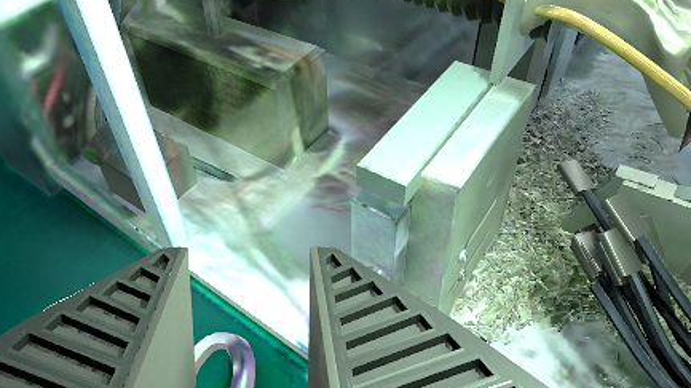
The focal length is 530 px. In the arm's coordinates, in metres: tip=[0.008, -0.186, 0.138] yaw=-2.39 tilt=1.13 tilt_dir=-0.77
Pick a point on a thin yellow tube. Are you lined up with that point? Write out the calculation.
Thin yellow tube: at (618, 48)
Going straight down, the gripper lands: below the picture
Offset right in the picture: about 0.104 m
Offset up in the picture: about 0.091 m
Picture right, in the arm's axes = (cos(yaw), sin(yaw)) = (cos(-2.39), sin(-2.39)) = (-0.731, -0.683)
Picture up, in the arm's axes = (-sin(yaw), cos(yaw)) = (0.683, -0.731)
Move = offset right * picture right + offset up * picture up = 0.104 * (-0.731, -0.683) + 0.091 * (0.683, -0.731) = (-0.014, -0.138) m
Target = tip + move = (0.008, -0.186) + (-0.014, -0.138) = (-0.006, -0.324) m
Length of the move = sqrt((-0.014)^2 + (-0.138)^2) = 0.139 m
Lined up (within 0.02 m)? 0.139 >= 0.02, so no
